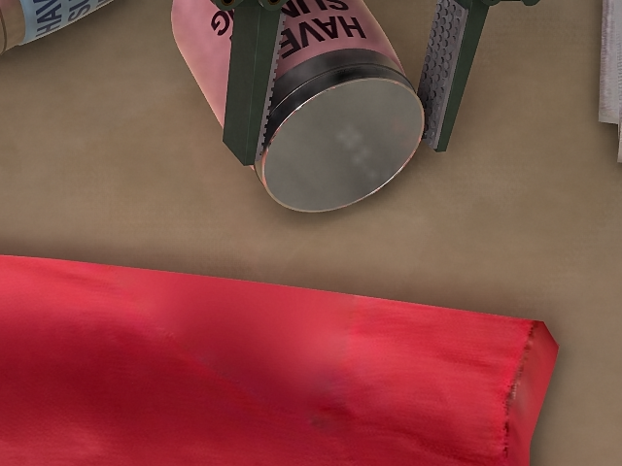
Q: What's the z-distance of the spot at pixel (576,75) from the camera?
A: The depth is 79.6 cm.
Q: How far does the camera sit from the spot at pixel (256,295)?
A: It's roughly 69.2 cm from the lens.
Q: how far away is the spot at pixel (430,210) from the camera in this shot
A: Roughly 74.6 cm.
Q: How far from the camera would you say the spot at pixel (494,343) is?
A: 67.3 cm or so.
Q: How far from the spot at pixel (256,295) is the spot at pixel (227,314)?
A: Looks like 1.5 cm.
Q: I want to know how far the spot at pixel (494,343) is from the spot at pixel (439,294).
A: Just about 4.9 cm.
